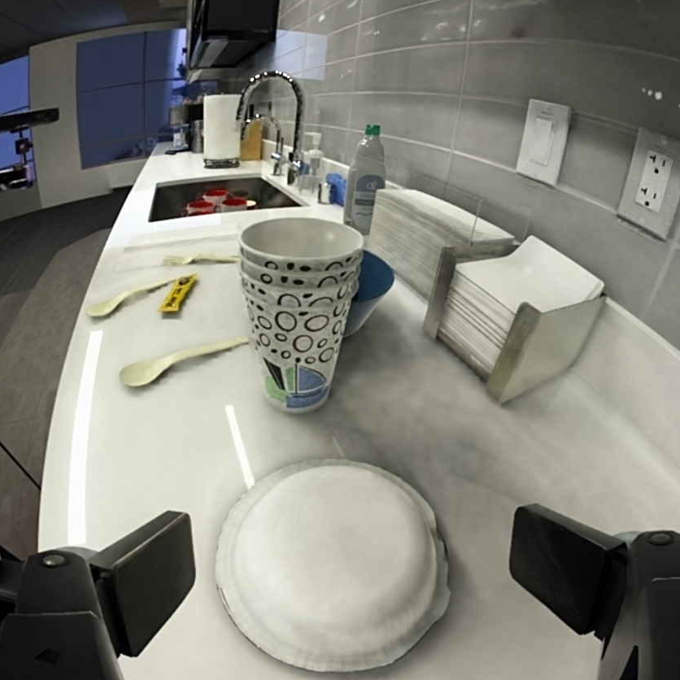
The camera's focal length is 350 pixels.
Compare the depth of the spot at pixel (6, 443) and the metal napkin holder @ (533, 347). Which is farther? The spot at pixel (6, 443).
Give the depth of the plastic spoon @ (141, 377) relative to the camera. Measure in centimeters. 31.4 cm.
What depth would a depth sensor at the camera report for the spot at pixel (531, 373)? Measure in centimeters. 32.9 cm.
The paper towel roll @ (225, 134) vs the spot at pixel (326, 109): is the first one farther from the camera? Yes.
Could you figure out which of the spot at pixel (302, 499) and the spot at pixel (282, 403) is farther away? The spot at pixel (282, 403).
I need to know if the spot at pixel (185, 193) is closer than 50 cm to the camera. No.
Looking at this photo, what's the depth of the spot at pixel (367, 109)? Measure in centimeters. 72.7 cm.
